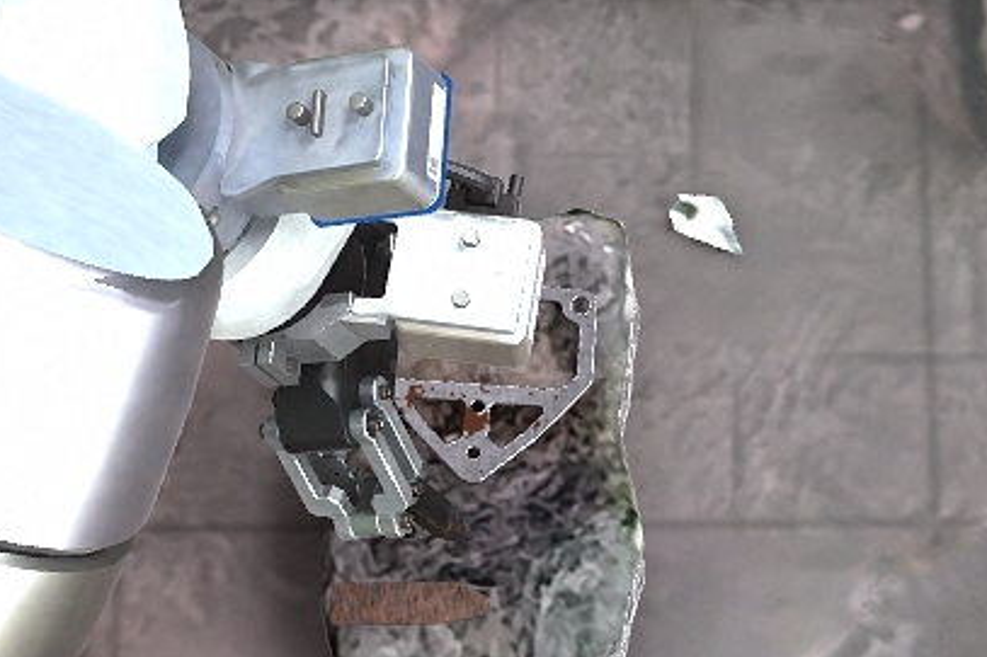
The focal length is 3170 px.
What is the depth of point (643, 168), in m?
1.203
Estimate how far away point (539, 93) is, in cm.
121.9
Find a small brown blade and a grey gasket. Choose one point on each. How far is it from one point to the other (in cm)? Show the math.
Small brown blade: pixel (428, 595), depth ≈ 109.9 cm
Grey gasket: pixel (466, 396), depth ≈ 112.2 cm
Gap in the image plane ≈ 7.0 cm
Depth gap = 112.2 − 109.9 = 2.3 cm
Distance = √(gap in the image plane² + depth gap²) = √(7.0² + 2.3²) = 7.4 cm
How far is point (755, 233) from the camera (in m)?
1.189
